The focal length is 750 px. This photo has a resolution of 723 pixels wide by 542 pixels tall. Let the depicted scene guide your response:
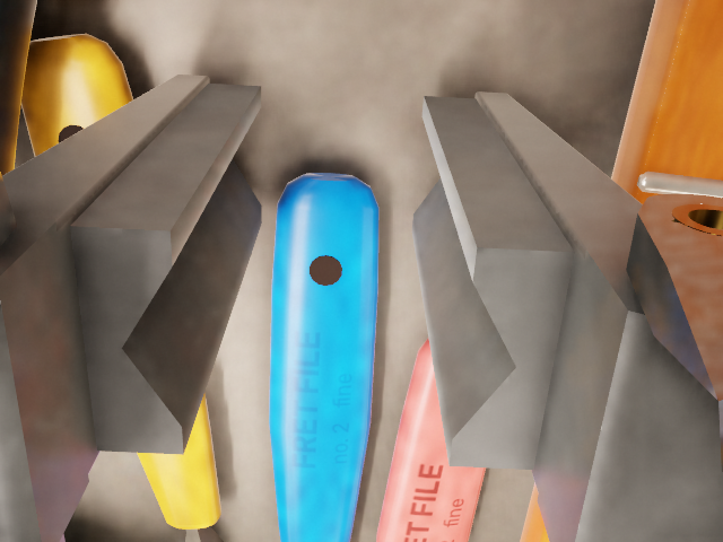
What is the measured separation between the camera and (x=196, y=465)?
13.2 cm

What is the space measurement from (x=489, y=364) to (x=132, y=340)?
0.101 ft

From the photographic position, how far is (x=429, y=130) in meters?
0.096

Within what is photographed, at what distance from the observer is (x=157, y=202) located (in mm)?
62

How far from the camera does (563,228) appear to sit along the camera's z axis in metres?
0.060

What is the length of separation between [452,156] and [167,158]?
1.16 inches

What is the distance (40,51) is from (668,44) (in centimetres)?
8.1

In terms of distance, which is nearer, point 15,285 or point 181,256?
point 15,285

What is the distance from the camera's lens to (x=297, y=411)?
0.127 metres

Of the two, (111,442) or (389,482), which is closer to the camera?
(111,442)

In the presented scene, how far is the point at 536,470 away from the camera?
65 mm

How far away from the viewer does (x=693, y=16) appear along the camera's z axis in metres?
0.082

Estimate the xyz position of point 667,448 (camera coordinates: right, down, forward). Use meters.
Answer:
(0.020, 0.012, 0.049)

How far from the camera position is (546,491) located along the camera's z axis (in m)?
0.062

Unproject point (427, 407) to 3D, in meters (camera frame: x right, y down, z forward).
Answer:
(0.011, 0.023, 0.126)

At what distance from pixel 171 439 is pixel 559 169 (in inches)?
1.76
